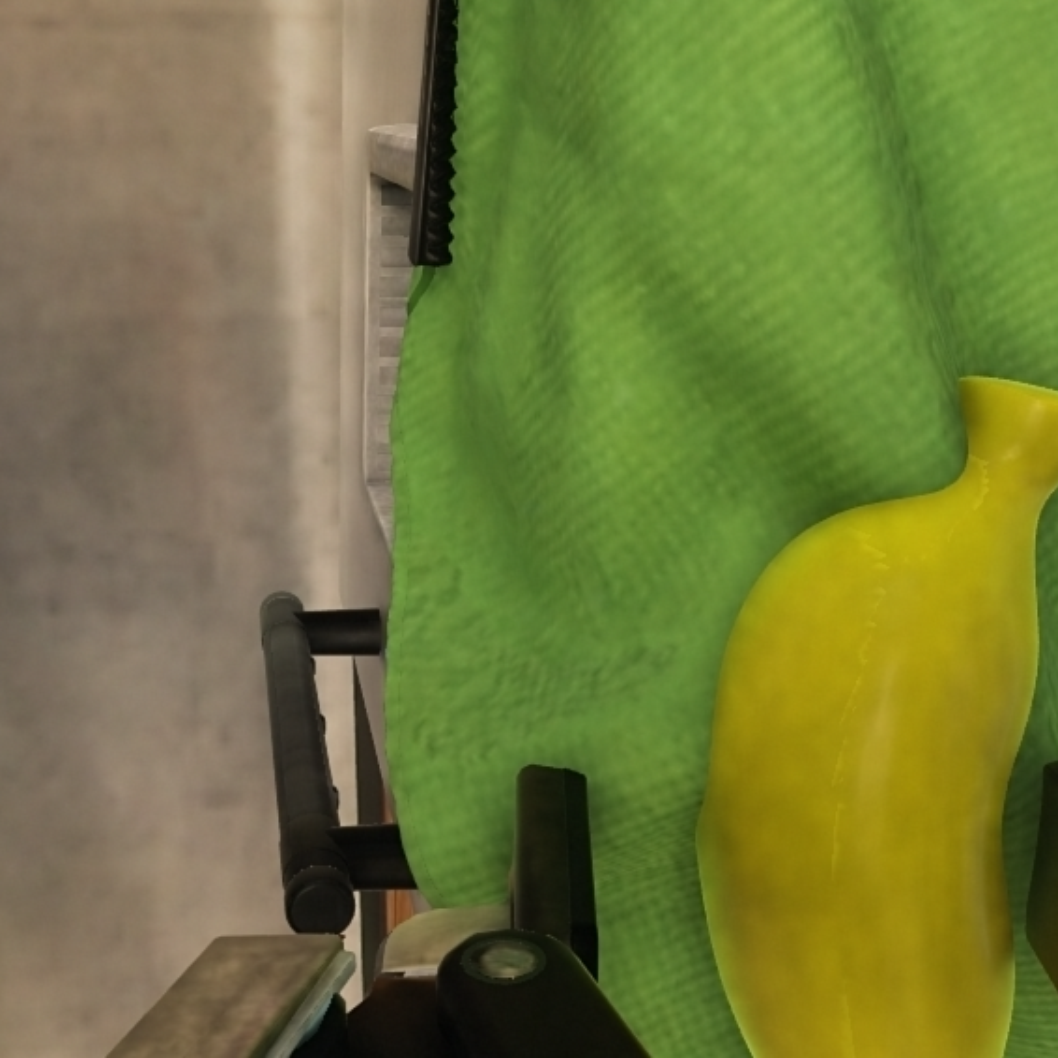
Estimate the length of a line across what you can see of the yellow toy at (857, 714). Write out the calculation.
True span ≈ 2.9 cm
Edges: (716, 692), (1020, 740)
Span in pixels = √((1020 - 716)² + (740 - 692)²) = 308 px
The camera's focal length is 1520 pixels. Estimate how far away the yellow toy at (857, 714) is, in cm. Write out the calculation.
Depth = focal length × true span / span in pixels = 1520 × 2.9 / 308 = 14.3 cm
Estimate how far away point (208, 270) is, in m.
0.717
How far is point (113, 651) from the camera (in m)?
0.758
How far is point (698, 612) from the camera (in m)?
0.161
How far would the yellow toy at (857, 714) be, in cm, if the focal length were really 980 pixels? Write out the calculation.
Depth = focal length × true span / span in pixels = 980 × 2.9 / 308 = 9.2 cm
